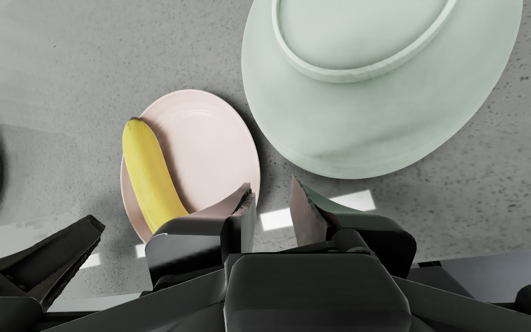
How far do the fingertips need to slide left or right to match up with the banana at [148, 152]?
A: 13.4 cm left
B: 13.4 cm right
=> A
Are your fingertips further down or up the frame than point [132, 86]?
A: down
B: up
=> A
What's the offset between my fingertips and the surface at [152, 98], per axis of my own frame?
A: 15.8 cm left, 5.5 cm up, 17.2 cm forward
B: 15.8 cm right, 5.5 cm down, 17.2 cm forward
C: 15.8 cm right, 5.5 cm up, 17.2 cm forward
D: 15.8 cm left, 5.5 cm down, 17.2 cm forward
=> A
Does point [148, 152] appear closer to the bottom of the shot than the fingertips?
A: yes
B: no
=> B
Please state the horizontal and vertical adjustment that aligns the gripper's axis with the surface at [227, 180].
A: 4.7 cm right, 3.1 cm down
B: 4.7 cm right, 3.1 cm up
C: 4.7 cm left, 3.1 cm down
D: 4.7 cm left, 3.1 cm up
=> C
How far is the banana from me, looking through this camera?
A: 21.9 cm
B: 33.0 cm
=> A
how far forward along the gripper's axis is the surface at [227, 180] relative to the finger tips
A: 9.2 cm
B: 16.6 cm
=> A
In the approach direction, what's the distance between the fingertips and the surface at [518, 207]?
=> 1.2 cm
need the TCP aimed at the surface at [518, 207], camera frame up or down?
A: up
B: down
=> B
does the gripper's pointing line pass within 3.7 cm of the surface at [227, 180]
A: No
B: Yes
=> A
